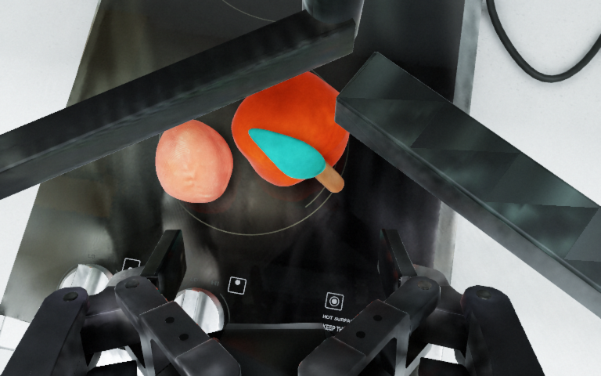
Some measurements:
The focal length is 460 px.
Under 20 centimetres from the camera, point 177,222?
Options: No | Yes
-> No
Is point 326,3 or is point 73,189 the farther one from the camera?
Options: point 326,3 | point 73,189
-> point 73,189
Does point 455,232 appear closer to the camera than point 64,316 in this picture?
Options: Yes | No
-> No
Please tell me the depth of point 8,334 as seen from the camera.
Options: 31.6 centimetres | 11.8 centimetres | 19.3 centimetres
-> 31.6 centimetres
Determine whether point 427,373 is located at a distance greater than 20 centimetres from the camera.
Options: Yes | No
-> No
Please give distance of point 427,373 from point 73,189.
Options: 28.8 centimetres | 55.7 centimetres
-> 28.8 centimetres
